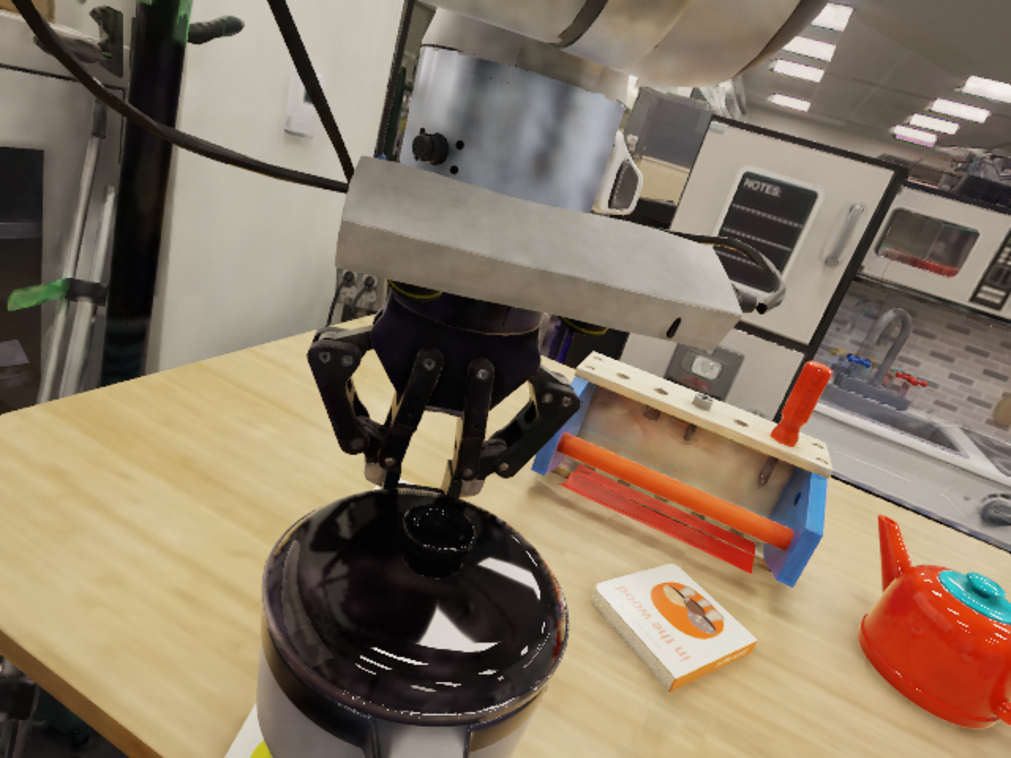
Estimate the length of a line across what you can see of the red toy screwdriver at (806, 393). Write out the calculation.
Actual size ≈ 8.1 cm
Endpoints: (781, 443), (821, 364)
Apparent size = √((821 − 781)² + (443 − 364)²) = 89 px
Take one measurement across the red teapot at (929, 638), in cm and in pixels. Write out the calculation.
Actual size ≈ 8.6 cm
Endpoints: (891, 685), (960, 601)
Apparent size = √((960 − 891)² + (685 − 601)²) = 109 px
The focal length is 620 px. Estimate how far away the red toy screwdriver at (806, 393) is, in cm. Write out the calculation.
Distance = focal length × actual size ÷ apparent size = 620 × 8.1 ÷ 89 = 56.4 cm
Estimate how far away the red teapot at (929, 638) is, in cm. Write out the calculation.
Distance = focal length × actual size ÷ apparent size = 620 × 8.6 ÷ 109 = 48.9 cm
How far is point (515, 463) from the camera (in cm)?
31.8
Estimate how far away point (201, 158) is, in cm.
102.9
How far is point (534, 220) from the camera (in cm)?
20.1
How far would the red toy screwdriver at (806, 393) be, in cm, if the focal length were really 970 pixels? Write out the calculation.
Distance = focal length × actual size ÷ apparent size = 970 × 8.1 ÷ 89 = 88.3 cm
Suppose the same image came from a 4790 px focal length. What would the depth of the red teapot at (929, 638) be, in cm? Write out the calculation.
Distance = focal length × actual size ÷ apparent size = 4790 × 8.6 ÷ 109 = 377.9 cm
